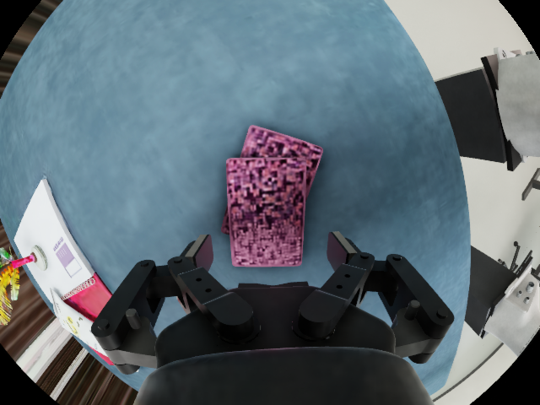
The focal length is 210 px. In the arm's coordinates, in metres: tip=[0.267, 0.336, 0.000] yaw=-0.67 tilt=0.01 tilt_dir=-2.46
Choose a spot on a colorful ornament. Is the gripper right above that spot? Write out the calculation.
Colorful ornament: at (40, 258)
Going straight down, the gripper lands at: (269, 236)
Gap right in the picture: about -0.339 m
Gap up in the picture: about -0.050 m
Picture right, in the arm's axes = (cos(yaw), sin(yaw)) = (cos(-0.67), sin(-0.67)) = (0.784, -0.621)
Picture up, in the arm's axes = (-sin(yaw), cos(yaw)) = (0.621, 0.784)
Move = gap right * picture right + gap up * picture up = -0.339 * (0.784, -0.621) + (-0.050) * (0.621, 0.784) = (-0.297, 0.171) m
New position = tip + move = (0.267, 0.336) + (-0.297, 0.171) = (-0.030, 0.507) m
Length of the move = sqrt((-0.297)^2 + 0.171^2) = 0.343 m
Lined up (within 0.02 m)? 0.343 >= 0.02, so no
